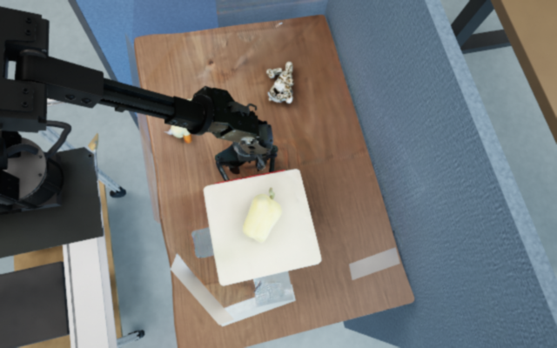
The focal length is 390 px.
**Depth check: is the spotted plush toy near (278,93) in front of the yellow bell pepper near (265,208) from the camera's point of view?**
No

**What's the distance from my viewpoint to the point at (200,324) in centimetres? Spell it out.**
Sixty-two centimetres

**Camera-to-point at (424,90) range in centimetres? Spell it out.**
Fifty-one centimetres

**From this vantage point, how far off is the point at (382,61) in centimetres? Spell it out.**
Sixty-one centimetres

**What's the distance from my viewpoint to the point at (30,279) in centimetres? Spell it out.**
Eighty-five centimetres

